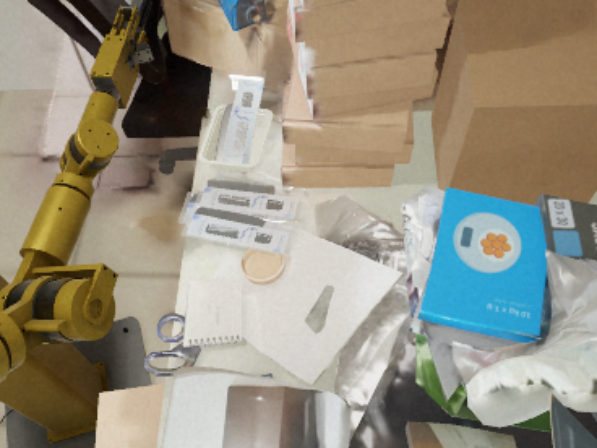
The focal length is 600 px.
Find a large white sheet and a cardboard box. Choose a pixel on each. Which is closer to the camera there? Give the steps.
Large white sheet: at (270, 330), depth: about 102.0 cm
Cardboard box: at (343, 52), depth: about 89.3 cm
Compare the depths: 89.3 < 102.0
Closer: cardboard box
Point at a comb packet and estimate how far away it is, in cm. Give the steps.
Pixel: (249, 195)
Edges: (199, 191), (309, 204)
Size in the image = sqrt((309 - 199)^2 + (204 - 191)^2) = 111 px
Real size: about 21.7 cm
Distance = focal length * real size / size in the image = 600 * 21.7 / 111 = 117.3 cm
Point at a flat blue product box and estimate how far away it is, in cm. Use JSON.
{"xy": [503, 268], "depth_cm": 80.9}
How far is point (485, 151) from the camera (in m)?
0.950
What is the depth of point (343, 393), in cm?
91.6
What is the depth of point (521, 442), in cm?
82.0
